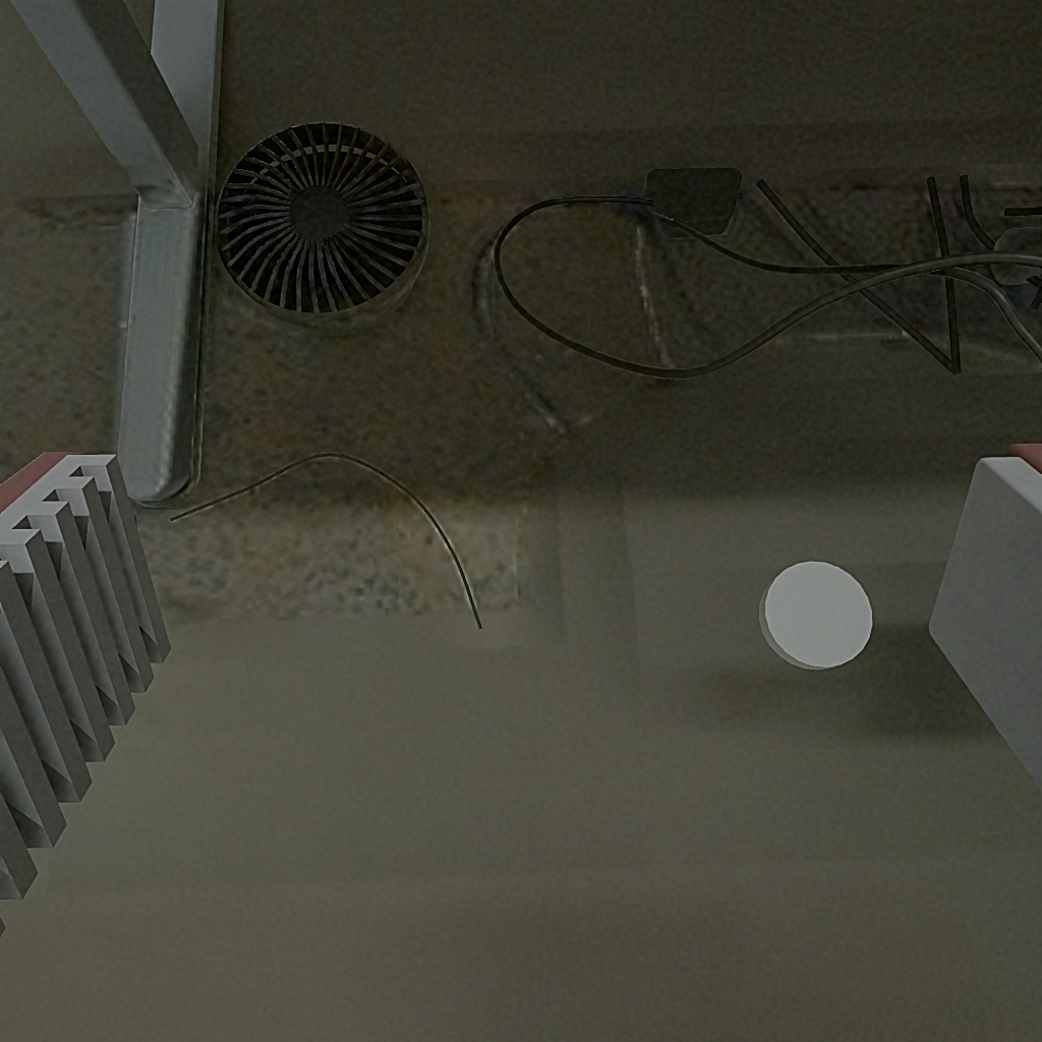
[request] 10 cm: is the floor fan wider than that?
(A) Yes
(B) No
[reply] A
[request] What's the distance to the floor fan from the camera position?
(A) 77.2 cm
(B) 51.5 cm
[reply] A
